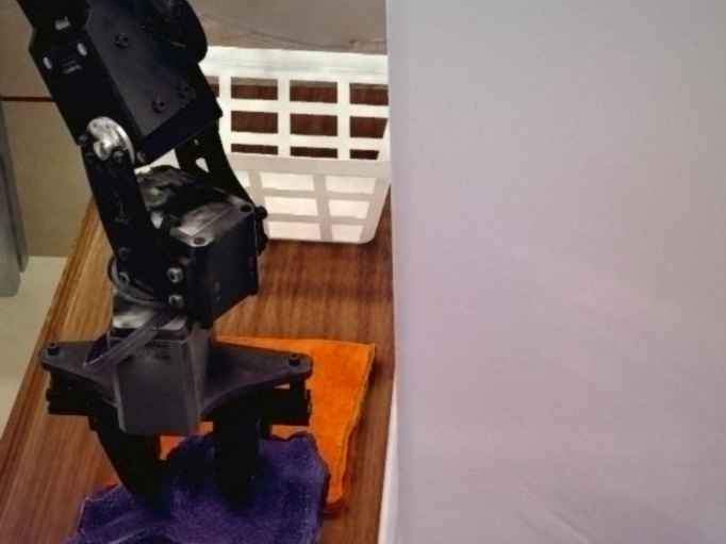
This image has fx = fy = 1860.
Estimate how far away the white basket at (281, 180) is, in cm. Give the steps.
Physical size ≈ 10.0 cm
Edges: (289, 239), (298, 50)
Size in pixels = √((298 - 289)² + (239 - 50)²) = 189 px
Depth = focal length · physical size / size in pixels = 1860 · 10.0 / 189 = 98.4 cm
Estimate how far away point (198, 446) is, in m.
0.72
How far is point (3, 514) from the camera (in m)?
0.78
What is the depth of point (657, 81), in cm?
56.8
